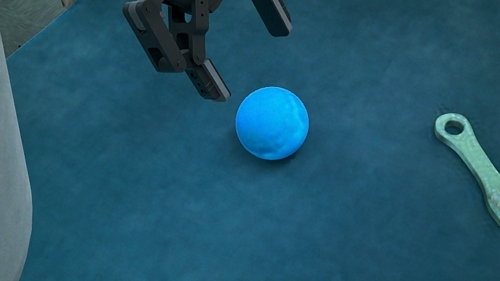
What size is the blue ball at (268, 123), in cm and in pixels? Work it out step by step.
Real size ≈ 6.2 cm
Opposite edges: (235, 123), (308, 123)
Size in pixels = 308 - 235 = 73 px
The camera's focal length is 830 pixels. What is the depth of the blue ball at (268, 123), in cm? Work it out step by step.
Distance from the camera = focal length · real size / size in pixels = 830 · 6.2 / 73 = 70.5 cm
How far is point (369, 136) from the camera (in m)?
0.742
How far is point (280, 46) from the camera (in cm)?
82.1
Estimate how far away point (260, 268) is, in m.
0.665
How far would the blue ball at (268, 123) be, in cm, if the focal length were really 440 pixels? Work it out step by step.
Distance from the camera = focal length · real size / size in pixels = 440 · 6.2 / 73 = 37.4 cm
